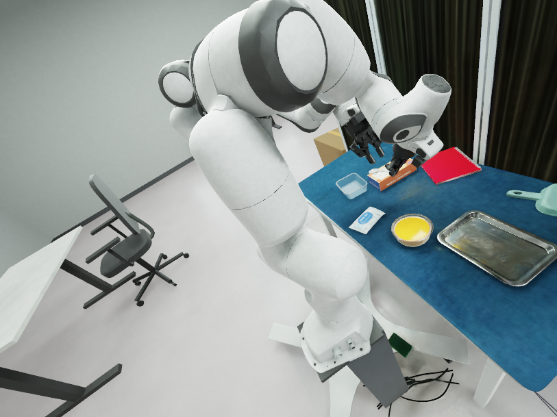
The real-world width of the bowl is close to 12 centimetres.
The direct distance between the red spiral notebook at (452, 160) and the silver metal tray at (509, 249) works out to 48 centimetres.
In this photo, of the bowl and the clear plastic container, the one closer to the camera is the bowl.
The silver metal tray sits 67 centimetres from the camera.
